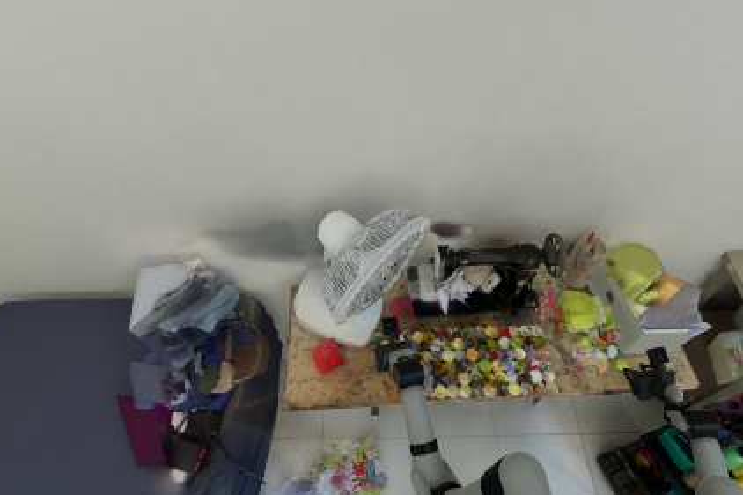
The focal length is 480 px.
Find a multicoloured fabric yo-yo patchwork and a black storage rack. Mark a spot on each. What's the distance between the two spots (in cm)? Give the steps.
Multicoloured fabric yo-yo patchwork: at (478, 390), depth: about 136.2 cm
Black storage rack: at (659, 462), depth: about 160.2 cm
Gap in the image plane: about 72.9 cm
Depth gap = 160.2 - 136.2 = 24.0 cm
Straight-line distance = sqrt(gap in the image plane^2 + depth gap^2) = sqrt(72.9^2 + 24.0^2) = 76.7 cm
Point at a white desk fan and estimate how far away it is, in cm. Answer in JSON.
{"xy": [321, 310], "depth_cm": 145.9}
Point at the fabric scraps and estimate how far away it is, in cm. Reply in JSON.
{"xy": [301, 492], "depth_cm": 189.3}
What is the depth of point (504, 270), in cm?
153.5
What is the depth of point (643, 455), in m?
1.72
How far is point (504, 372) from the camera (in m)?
1.40
